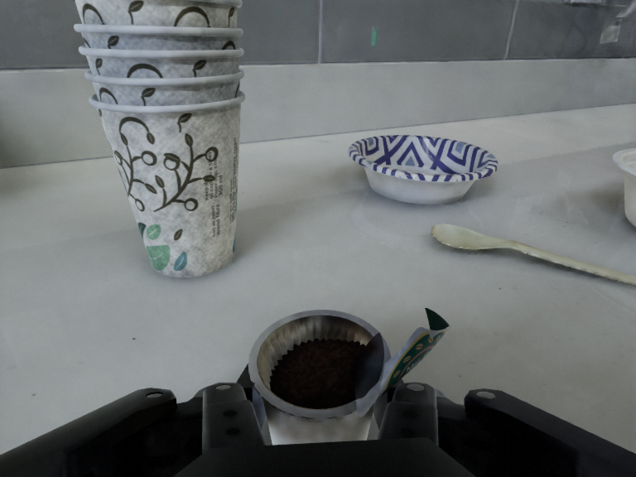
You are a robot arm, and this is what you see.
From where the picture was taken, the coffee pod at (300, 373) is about 15.0 cm away.
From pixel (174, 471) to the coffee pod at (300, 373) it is 5.4 cm.
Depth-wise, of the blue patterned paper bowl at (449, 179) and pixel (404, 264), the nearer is pixel (404, 264).
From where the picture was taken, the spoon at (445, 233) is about 33.0 cm away.
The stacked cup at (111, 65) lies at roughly 20.3 cm from the camera.
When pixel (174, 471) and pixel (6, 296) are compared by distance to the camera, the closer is pixel (174, 471).
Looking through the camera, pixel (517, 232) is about 34.6 cm away.
